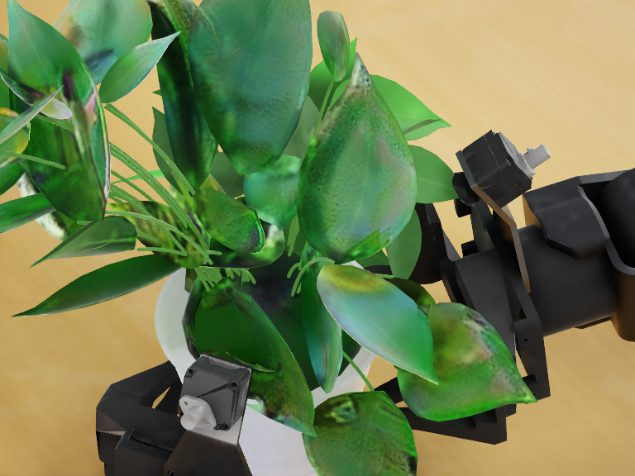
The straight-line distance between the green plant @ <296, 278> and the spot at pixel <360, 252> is seven centimetres.
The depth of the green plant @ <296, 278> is ninety-two centimetres.
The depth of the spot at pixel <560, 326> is ninety-six centimetres.
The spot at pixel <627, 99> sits one hundred twenty-three centimetres from the camera.
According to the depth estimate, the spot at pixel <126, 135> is one hundred nineteen centimetres from the camera.
